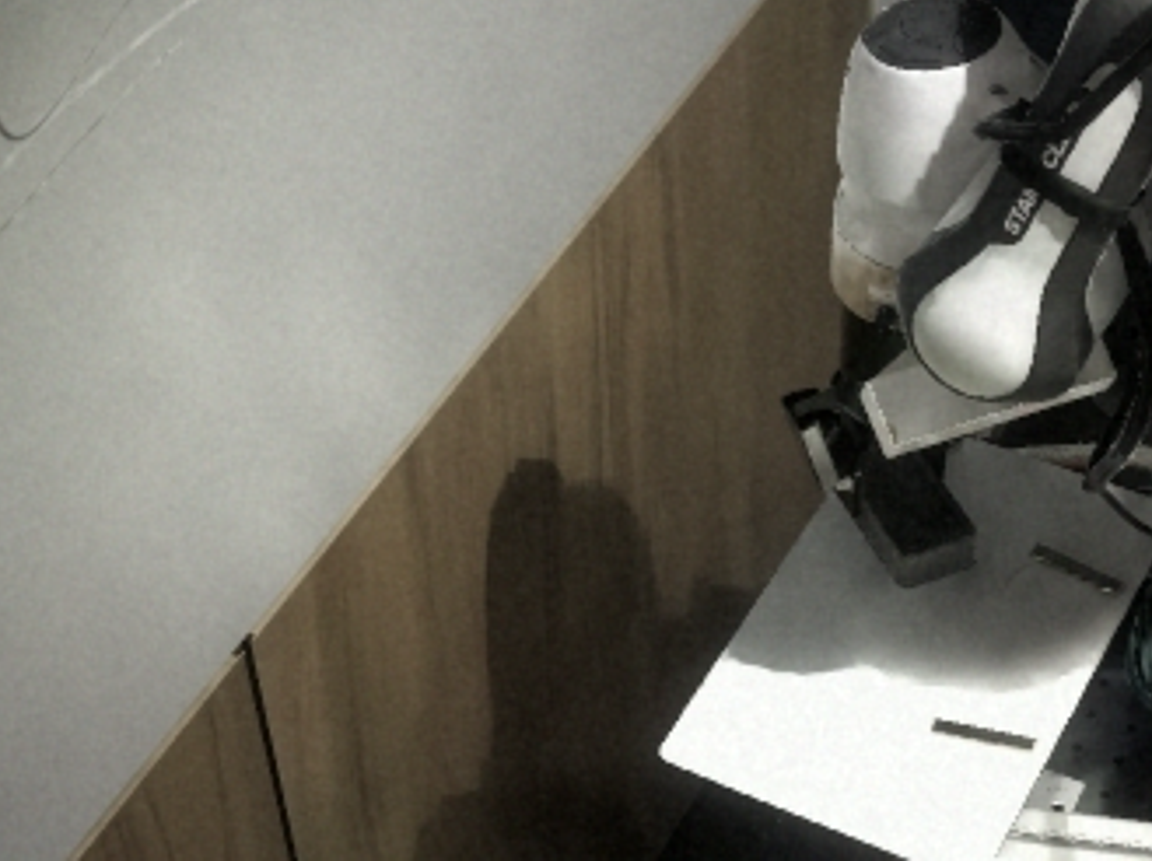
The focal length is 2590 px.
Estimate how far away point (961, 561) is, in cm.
150.1
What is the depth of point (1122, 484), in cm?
166.0
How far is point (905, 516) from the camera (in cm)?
150.3
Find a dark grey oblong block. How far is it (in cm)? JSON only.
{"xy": [943, 547], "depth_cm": 148.7}
